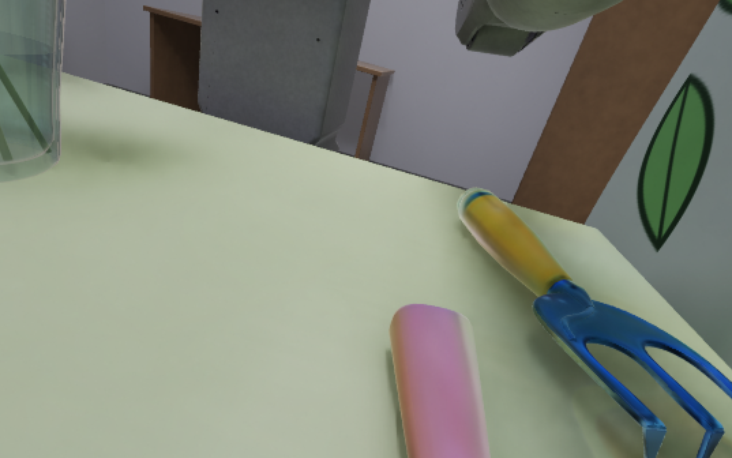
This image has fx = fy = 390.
Question: Which of the blue rake seen at (499, 228) and the point at (269, 94) is at the greater distance from the camera?
Answer: The point at (269, 94).

Question: From this vantage point, how far off is the trowel seen at (460, 445)?
Answer: 4.4 inches.

Question: Distance, the blue rake seen at (499, 228) to the trowel seen at (460, 445)?
Answer: 7.2 inches.

Question: Judging by depth only, is the point at (610, 344) nearer to the viewer than the point at (233, 52)? Yes or no?
Answer: Yes.

Question: The point at (593, 7) is how far from the camera?
Answer: 9.9 inches.

Question: Which is farther out, the point at (412, 423) or the point at (221, 10)?
Answer: The point at (221, 10).

Question: Find the distance between the point at (318, 63) and the camera.
Answer: 19.7 inches.

